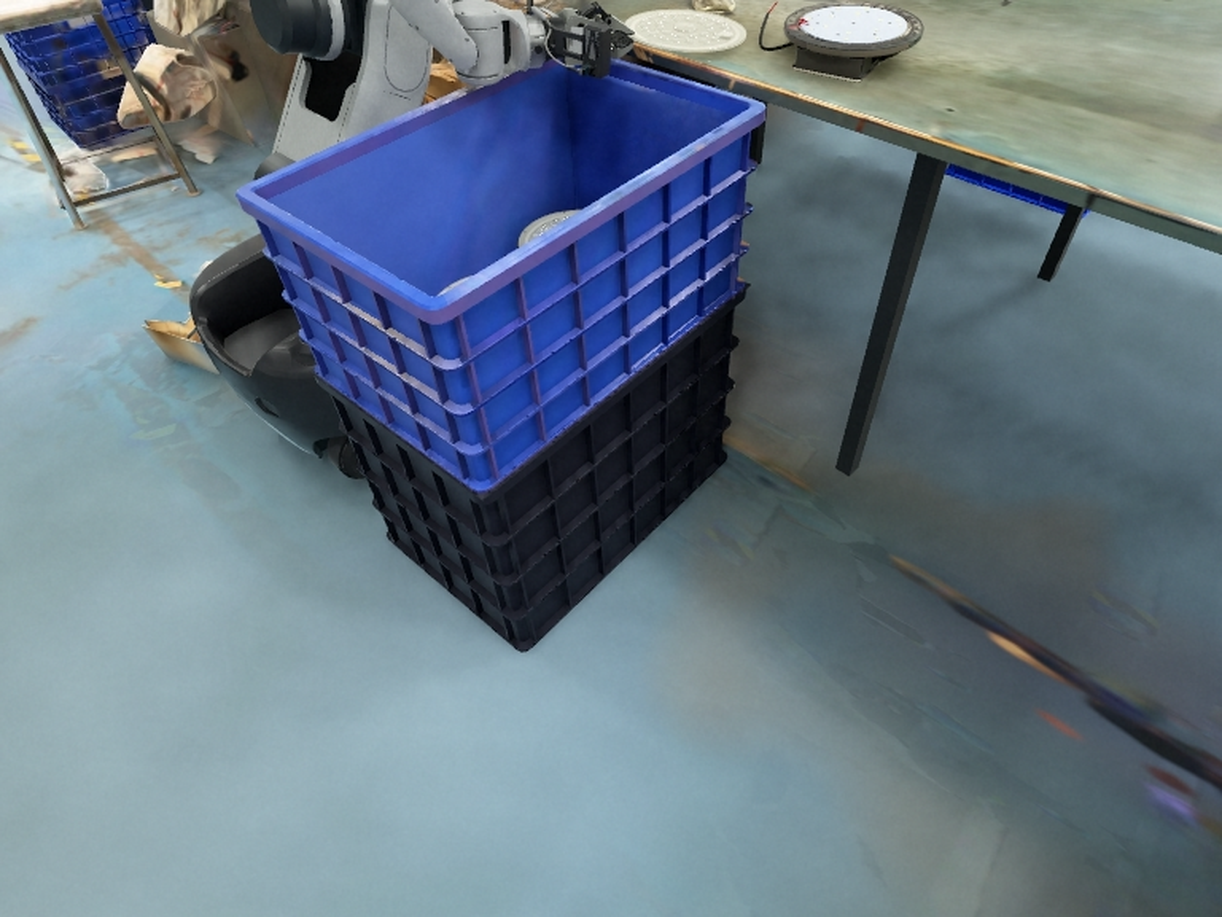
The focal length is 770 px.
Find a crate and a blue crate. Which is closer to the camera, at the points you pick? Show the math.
Crate: at (544, 537), depth: about 126.5 cm
Blue crate: at (607, 314), depth: about 106.8 cm
Depths: 106.8 < 126.5
Closer: blue crate
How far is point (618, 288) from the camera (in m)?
1.08
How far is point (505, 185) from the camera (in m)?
1.35
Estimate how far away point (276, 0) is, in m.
1.25
